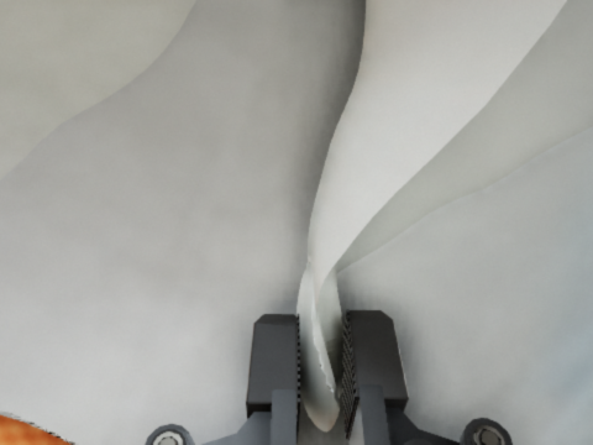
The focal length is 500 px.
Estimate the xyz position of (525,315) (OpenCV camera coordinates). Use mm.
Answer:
(45, 18, 99)

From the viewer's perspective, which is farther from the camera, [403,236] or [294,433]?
[403,236]

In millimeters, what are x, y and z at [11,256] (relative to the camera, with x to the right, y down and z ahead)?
(-64, 8, 112)

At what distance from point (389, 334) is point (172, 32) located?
74 mm

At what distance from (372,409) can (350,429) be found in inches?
0.53

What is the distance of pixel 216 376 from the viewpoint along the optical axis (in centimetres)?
10.7

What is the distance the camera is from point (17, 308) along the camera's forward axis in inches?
4.50

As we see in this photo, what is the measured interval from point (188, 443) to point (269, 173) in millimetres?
54

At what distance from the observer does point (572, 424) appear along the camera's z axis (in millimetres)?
102

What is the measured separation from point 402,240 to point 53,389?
0.086m

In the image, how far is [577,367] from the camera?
9.9cm

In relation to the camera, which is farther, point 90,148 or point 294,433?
point 90,148

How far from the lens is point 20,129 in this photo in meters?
0.107

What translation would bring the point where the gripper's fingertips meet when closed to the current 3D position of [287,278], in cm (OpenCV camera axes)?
(-0.7, -0.7, 0.2)

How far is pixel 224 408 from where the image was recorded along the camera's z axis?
0.106 metres

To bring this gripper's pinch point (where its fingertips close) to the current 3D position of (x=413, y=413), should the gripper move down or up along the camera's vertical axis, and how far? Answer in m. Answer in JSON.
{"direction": "down", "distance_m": 0.019}

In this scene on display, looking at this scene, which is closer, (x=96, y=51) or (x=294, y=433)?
(x=294, y=433)

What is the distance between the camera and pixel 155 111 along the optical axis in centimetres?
10.7

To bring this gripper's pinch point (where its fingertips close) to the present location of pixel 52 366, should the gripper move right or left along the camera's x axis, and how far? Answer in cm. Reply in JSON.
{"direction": "left", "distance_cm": 6.1}

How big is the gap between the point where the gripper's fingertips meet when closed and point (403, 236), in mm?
24

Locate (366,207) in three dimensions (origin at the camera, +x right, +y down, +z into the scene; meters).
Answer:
(0.007, -0.001, 0.048)

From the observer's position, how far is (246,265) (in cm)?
10.7

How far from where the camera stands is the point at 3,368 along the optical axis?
0.116 m

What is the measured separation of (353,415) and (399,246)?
3.5 centimetres

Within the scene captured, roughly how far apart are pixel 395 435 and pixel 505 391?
32 millimetres
